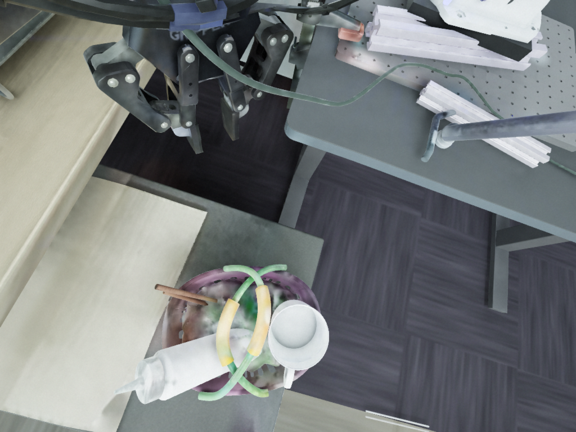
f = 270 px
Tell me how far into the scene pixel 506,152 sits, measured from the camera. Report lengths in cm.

Looks like 44.7 cm.

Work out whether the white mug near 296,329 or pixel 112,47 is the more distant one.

The white mug near 296,329 is farther.

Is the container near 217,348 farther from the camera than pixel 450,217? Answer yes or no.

no

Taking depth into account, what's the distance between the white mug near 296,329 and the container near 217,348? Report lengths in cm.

~11.4 cm

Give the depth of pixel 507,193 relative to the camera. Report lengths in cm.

About 43.1 cm.

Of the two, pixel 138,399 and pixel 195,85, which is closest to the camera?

Pixel 195,85 is in front.

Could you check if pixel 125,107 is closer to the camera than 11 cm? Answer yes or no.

no

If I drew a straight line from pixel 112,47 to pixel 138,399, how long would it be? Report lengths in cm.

Roughly 46.5 cm.

